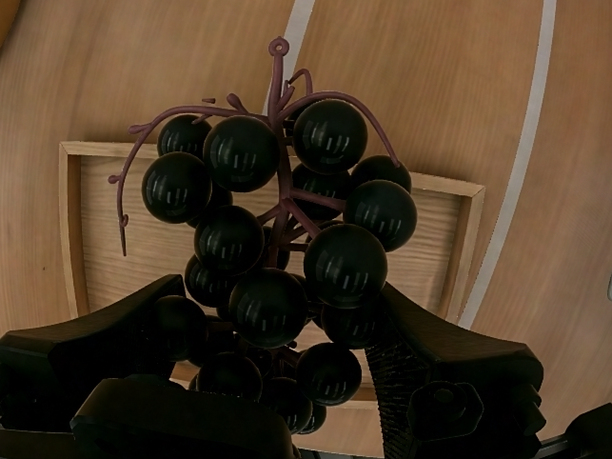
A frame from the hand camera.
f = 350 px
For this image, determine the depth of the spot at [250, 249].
3.7 inches
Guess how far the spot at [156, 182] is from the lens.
3.4 inches
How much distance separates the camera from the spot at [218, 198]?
4.3 inches
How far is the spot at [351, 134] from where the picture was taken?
3.3 inches
